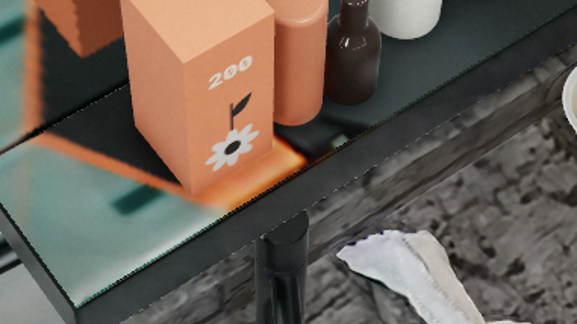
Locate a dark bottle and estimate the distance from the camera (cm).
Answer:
(352, 62), 88.2 cm

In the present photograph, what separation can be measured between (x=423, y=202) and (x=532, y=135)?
0.405ft

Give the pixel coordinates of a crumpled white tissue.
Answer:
(439,306)

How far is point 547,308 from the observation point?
1.311m

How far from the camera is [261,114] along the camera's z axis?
864 mm

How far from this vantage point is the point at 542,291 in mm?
1320

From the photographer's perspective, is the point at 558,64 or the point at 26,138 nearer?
the point at 26,138

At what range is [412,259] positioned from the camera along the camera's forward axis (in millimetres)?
1314

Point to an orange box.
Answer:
[194, 47]

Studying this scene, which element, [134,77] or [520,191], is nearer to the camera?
[134,77]

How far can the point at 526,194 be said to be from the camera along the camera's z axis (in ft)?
4.496

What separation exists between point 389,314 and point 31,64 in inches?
21.06

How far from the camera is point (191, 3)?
0.795 meters

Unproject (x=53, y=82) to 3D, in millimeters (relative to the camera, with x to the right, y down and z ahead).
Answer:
(-133, -45, 882)

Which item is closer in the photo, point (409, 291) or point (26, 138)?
point (26, 138)

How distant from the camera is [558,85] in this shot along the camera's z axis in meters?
1.378

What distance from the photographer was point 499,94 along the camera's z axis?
134.0 centimetres

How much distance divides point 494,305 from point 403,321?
79 millimetres

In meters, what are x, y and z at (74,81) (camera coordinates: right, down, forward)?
(-0.122, -0.046, 0.893)

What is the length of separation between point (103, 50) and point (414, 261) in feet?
1.626
